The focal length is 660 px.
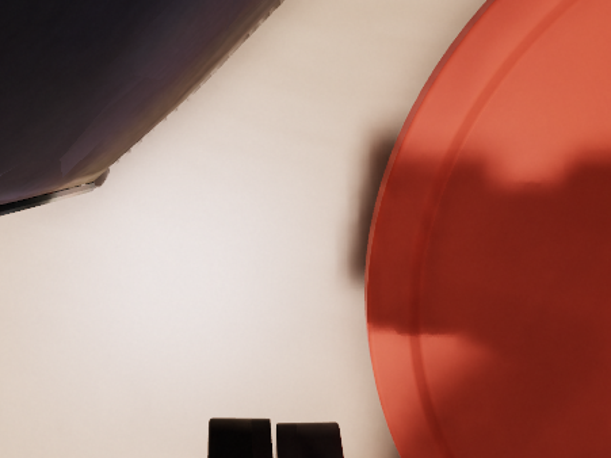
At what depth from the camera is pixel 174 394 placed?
146 millimetres

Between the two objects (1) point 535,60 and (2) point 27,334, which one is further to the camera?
(2) point 27,334

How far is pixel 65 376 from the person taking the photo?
148mm

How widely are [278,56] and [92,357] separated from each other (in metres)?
0.078

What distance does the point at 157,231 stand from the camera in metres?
0.138

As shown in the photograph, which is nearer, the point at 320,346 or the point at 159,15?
the point at 159,15

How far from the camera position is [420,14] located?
4.82 inches

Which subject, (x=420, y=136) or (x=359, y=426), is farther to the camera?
(x=359, y=426)

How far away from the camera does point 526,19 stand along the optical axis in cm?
11.1

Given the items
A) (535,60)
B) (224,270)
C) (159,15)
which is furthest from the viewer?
(224,270)

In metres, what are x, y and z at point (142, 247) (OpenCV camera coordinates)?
(-0.035, 0.004, 0.139)

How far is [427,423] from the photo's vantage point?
12.9 cm

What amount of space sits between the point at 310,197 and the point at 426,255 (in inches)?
1.00

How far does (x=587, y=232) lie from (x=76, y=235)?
3.95 inches

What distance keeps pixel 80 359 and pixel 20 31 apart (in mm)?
95

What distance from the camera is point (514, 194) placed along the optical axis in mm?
119

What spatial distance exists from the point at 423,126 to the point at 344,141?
1.8 centimetres

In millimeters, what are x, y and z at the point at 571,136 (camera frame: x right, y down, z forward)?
(44, -16, 116)

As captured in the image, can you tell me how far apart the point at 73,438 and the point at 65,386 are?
1.3 centimetres

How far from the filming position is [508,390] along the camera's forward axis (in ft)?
0.415

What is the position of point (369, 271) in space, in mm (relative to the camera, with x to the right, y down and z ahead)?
(12, 8, 124)

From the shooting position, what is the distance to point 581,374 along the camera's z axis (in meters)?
0.124

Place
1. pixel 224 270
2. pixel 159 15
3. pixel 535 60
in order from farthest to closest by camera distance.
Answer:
pixel 224 270 → pixel 535 60 → pixel 159 15
